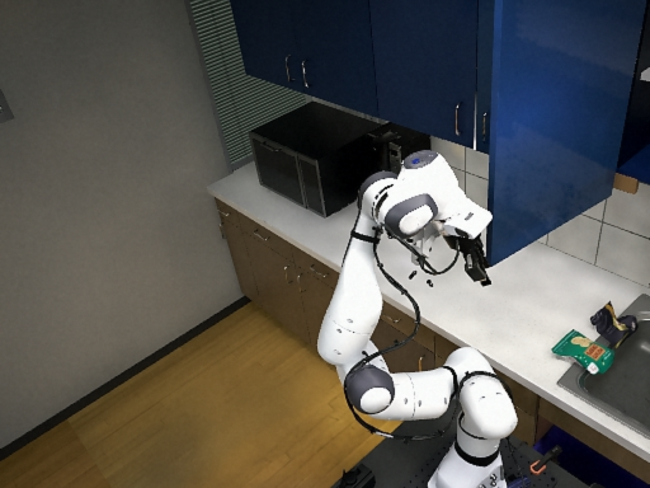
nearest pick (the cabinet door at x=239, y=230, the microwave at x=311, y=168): the microwave
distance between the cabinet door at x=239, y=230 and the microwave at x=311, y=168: 2.4 ft
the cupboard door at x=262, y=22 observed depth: 8.1 ft
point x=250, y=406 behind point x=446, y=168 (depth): 6.1 ft
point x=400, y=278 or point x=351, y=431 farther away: point x=351, y=431
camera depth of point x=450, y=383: 4.7 ft
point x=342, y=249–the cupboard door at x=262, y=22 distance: 3.3 ft
